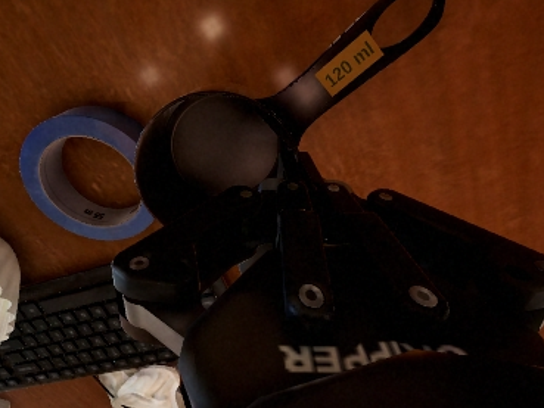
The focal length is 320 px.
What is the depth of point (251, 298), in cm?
8.0
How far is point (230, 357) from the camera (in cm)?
6.6
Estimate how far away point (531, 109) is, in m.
0.225
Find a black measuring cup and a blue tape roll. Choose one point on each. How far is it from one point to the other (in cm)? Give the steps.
Black measuring cup: at (248, 127), depth: about 18.3 cm
Blue tape roll: at (93, 217), depth: about 27.7 cm
Offset in the image plane: about 14.4 cm
Depth offset = 27.7 - 18.3 = 9.4 cm
Straight-line distance = sqrt(offset in the image plane^2 + depth offset^2) = sqrt(14.4^2 + 9.4^2) = 17.2 cm
